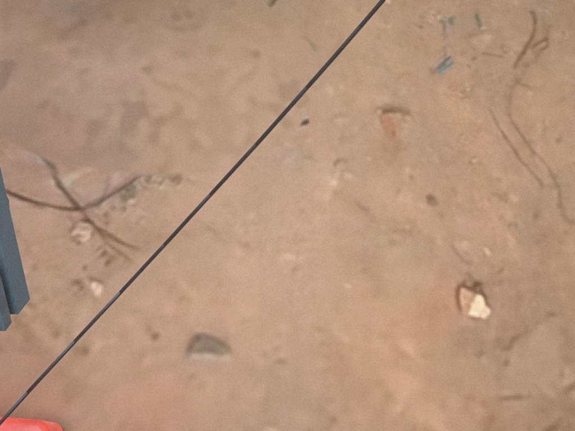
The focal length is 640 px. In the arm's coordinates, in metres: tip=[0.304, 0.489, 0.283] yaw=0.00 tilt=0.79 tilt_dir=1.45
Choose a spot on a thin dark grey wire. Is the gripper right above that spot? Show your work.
Thin dark grey wire: at (290, 107)
Where the gripper would land: (260, 400)
Error right in the image ≈ 0.007 m
Error up in the image ≈ 0.120 m
Image right, in the arm's axes = (cos(yaw), sin(yaw)) = (cos(0.00), sin(0.00)) = (1.000, 0.000)
Image up, in the arm's axes = (-sin(yaw), cos(yaw)) = (0.000, 1.000)
Move = error right × image right + error up × image up = 0.007 × (1.000, 0.000) + 0.120 × (0.000, 1.000) = (0.007, 0.120) m
Target = tip + move = (0.304, 0.489) + (0.007, 0.120) = (0.311, 0.609) m
Length of the move = √(0.007² + 0.120²) = 0.120 m
Lined up (within 0.02 m)? 0.120 ≥ 0.02, so no
